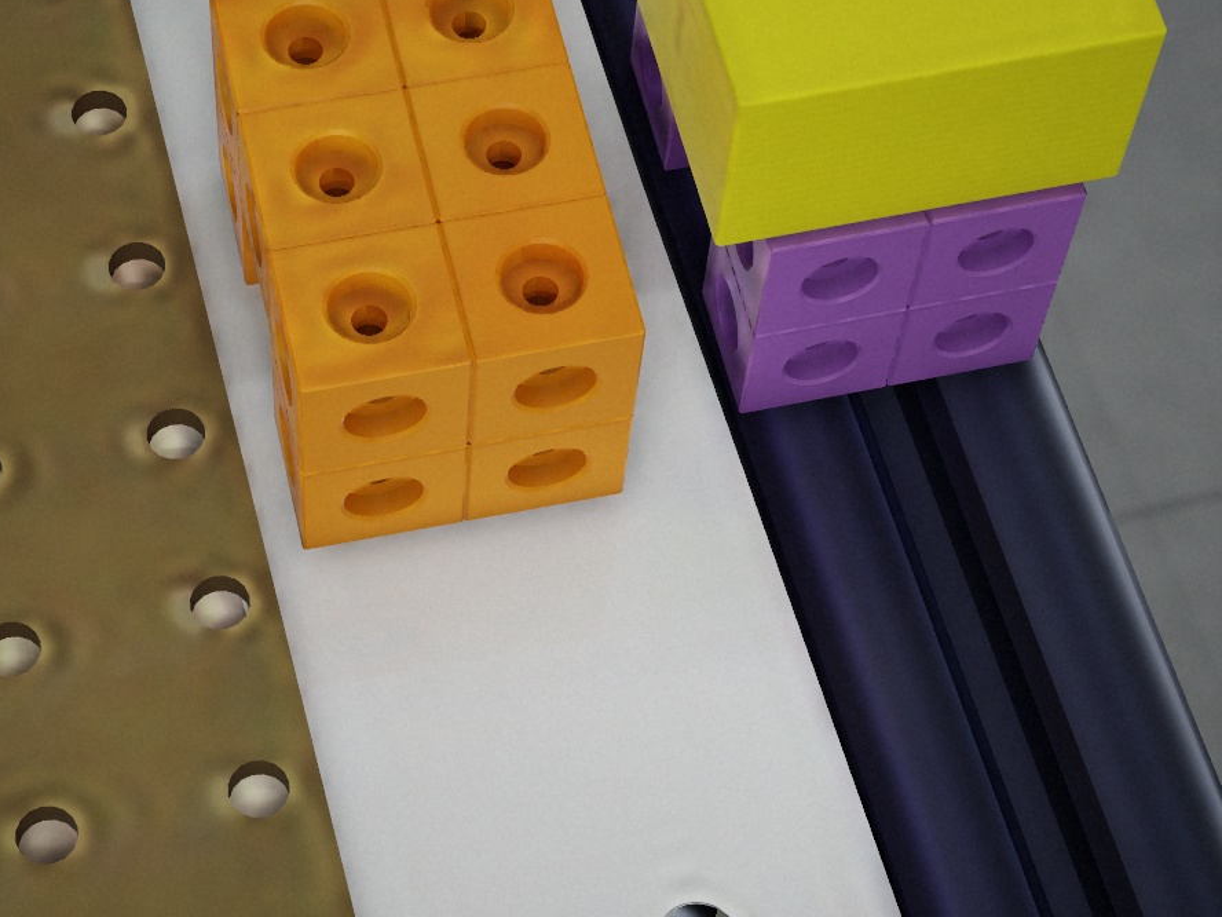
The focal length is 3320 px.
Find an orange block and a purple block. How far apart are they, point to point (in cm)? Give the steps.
Orange block: at (386, 156), depth: about 40.1 cm
Purple block: at (877, 327), depth: about 42.7 cm
Gap across the image: about 6.5 cm
Depth gap = 42.7 - 40.1 = 2.6 cm
Distance = sqrt(gap across the image^2 + depth gap^2) = sqrt(6.5^2 + 2.6^2) = 7.0 cm
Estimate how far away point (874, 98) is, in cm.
38.3
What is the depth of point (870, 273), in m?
0.418
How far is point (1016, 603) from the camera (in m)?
0.428
